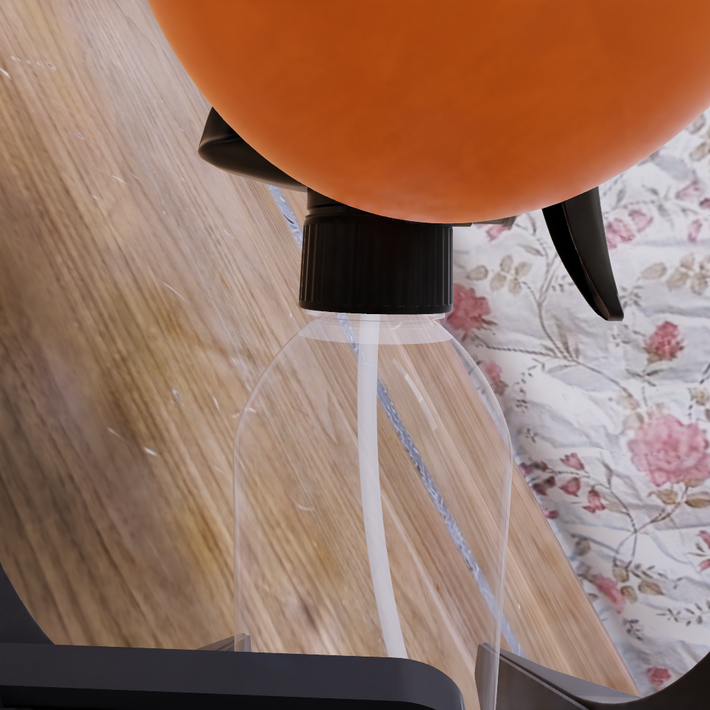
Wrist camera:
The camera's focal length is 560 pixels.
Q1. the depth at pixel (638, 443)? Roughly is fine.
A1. Pixel (638, 443) appears at a camera distance of 24 inches.

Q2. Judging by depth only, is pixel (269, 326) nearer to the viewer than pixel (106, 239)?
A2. No.

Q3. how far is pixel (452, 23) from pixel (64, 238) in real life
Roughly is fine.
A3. The distance separating pixel (64, 238) and pixel (452, 23) is roughly 10 inches.

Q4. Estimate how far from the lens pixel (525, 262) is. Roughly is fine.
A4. The image puts pixel (525, 262) at a depth of 24 inches.

